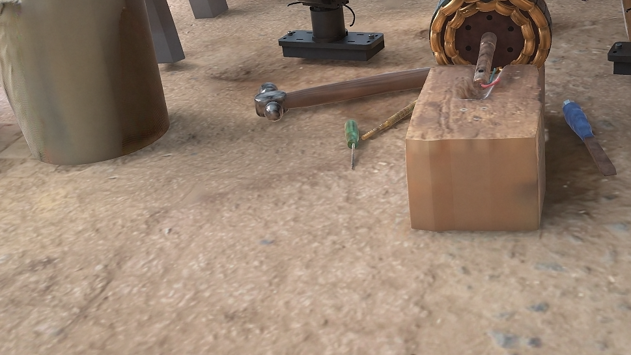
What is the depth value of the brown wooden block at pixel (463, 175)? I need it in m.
about 1.00 m
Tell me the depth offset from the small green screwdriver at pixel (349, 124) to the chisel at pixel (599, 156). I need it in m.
about -0.18 m
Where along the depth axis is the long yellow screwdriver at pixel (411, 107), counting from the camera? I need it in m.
about 1.38 m
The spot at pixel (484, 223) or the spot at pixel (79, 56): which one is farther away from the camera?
the spot at pixel (79, 56)
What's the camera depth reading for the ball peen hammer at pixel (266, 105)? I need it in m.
about 1.43 m
